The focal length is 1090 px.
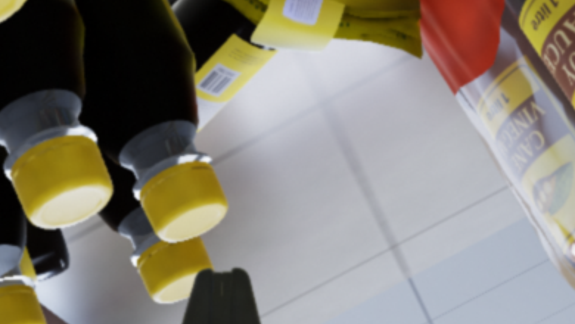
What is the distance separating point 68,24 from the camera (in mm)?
379

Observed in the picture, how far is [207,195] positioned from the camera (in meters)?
0.408

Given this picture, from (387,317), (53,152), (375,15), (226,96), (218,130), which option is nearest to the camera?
(53,152)

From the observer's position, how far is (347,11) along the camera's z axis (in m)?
0.486

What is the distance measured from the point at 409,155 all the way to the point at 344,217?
0.099m

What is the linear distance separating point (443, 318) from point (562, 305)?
39.3 cm

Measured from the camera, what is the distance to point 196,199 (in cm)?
40.5

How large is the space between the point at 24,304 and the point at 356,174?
0.531 meters

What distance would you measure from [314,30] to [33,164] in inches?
6.80

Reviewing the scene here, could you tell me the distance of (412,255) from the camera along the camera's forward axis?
1.219m

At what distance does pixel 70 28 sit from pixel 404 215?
2.439 ft

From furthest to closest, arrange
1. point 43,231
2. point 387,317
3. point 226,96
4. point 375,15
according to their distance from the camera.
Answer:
point 387,317 → point 43,231 → point 226,96 → point 375,15

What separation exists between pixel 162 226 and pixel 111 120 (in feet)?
0.153

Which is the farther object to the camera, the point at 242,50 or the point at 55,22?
the point at 242,50

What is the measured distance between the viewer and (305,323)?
4.150 ft

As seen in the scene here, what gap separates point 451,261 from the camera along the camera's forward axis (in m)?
1.313

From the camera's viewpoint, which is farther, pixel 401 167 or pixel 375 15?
pixel 401 167

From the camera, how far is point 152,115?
0.416 m

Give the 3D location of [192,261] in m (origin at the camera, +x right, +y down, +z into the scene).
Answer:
(-0.041, 0.043, 0.464)

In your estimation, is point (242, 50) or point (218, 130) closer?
point (242, 50)

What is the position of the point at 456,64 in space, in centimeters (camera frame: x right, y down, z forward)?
(8.7, -5.0, 56.3)

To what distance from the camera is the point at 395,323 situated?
4.773 ft

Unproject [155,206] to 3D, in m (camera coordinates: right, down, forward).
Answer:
(-0.050, 0.017, 0.409)
